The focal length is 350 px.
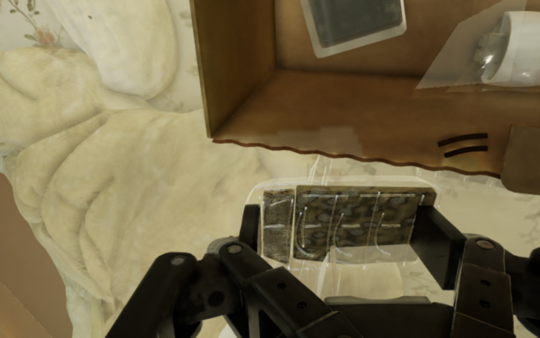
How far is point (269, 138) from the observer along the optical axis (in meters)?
0.155

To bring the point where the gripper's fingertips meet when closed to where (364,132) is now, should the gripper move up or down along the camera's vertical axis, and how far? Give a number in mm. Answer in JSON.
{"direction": "up", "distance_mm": 39}

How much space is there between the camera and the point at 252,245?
12.7 cm

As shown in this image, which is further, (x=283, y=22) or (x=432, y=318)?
(x=283, y=22)

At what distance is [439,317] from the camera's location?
9.1cm

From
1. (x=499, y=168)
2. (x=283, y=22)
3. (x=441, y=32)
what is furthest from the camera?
(x=283, y=22)

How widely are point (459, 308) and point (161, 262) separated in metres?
0.086

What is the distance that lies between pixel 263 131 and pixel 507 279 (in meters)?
0.105

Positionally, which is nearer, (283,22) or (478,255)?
(478,255)

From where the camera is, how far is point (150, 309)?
0.092 meters

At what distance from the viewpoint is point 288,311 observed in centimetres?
8.4

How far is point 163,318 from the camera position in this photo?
0.090 m

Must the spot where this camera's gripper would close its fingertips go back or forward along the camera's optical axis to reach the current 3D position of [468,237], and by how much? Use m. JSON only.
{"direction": "back", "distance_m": 0.038}

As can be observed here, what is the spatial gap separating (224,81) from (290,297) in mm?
105

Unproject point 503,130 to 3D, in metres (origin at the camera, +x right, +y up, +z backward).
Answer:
(0.103, 0.017, -0.154)

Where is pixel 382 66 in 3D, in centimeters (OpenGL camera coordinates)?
(6.7, 6.1, -20.7)

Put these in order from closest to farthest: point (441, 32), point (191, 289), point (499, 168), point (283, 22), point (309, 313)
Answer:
point (309, 313) → point (191, 289) → point (499, 168) → point (441, 32) → point (283, 22)

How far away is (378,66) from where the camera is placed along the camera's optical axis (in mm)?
207

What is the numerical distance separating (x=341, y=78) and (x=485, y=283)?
0.467ft

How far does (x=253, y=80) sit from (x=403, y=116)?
0.081m

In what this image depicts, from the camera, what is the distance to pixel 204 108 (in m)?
0.149

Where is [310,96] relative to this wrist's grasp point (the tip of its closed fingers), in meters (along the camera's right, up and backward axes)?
(-0.009, 0.061, -0.017)

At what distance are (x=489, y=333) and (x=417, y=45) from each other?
0.163 metres

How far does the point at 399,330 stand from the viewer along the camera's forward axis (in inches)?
3.40

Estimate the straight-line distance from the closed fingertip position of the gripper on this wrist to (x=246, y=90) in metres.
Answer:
0.078

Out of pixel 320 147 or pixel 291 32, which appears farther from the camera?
pixel 291 32

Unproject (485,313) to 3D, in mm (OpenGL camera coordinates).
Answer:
(51, -34, -83)
